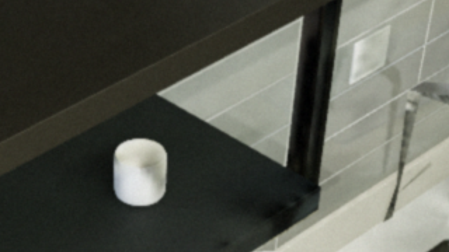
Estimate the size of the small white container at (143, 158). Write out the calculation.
Real size ≈ 9.4 cm
Opposite edges: (140, 138), (140, 205)
Size in pixels = 205 - 138 = 67 px
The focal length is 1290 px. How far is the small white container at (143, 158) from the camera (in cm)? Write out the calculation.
Distance from the camera = focal length × real size / size in pixels = 1290 × 9.4 / 67 = 181.0 cm
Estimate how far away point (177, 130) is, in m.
1.913
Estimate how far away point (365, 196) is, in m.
2.663
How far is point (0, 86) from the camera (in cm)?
138.8
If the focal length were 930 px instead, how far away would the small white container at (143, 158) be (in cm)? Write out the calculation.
Distance from the camera = focal length × real size / size in pixels = 930 × 9.4 / 67 = 130.5 cm
